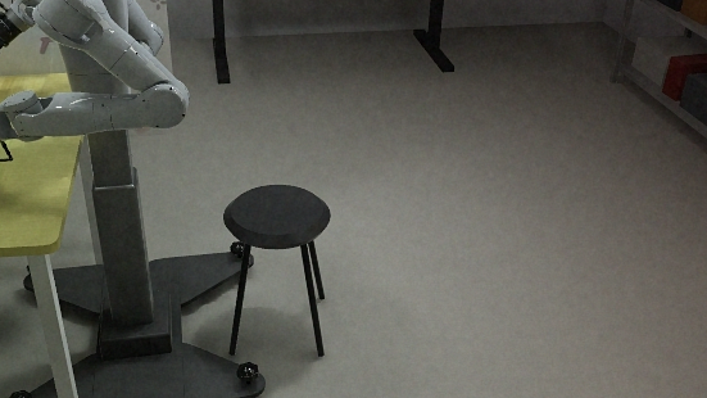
The stool at 257,217 lies at roughly 2.27 meters from the camera.
Measured point to point, the surface at 531,307 and the stool at 257,217 are 1.05 meters apart.
The z-distance from the camera to the surface at 444,218 is 3.15 meters.
Between the surface at 184,145 and the surface at 194,356, the lens is nearest to the surface at 194,356.
From the lens, the surface at 137,233 is about 2.15 meters away.
The surface at 140,389 and the surface at 531,307 differ in depth, and the closer of them is the surface at 140,389.
The actual distance between the surface at 413,247 and the surface at 140,389 is close to 1.19 meters.
The photo places the surface at 413,247 at a depth of 2.97 meters.
